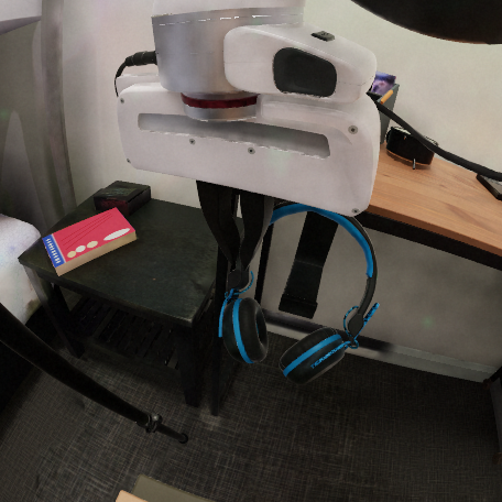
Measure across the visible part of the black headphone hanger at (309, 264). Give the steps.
True size ≈ 3.8 cm
Edges: (294, 260), (322, 268)
Apparent size = √((322 - 294)² + (268 - 260)²) = 29 px
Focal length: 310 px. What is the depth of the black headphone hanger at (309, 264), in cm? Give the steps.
Depth = focal length × true size / apparent size = 310 × 3.8 / 29 = 40.6 cm
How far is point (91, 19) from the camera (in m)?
0.544
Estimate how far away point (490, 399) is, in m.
0.992
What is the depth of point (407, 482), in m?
0.738
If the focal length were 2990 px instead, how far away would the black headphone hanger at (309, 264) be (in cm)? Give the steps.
Depth = focal length × true size / apparent size = 2990 × 3.8 / 29 = 391.8 cm
